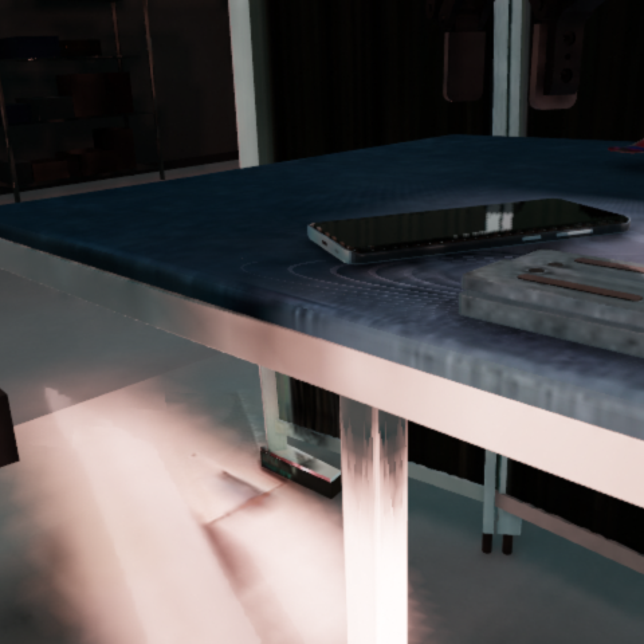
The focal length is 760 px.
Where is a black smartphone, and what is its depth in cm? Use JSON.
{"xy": [511, 218], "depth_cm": 41.7}
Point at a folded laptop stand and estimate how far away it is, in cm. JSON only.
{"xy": [641, 319], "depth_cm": 24.1}
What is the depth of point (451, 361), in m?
0.264
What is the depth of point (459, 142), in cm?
85.7
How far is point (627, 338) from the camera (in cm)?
24.7
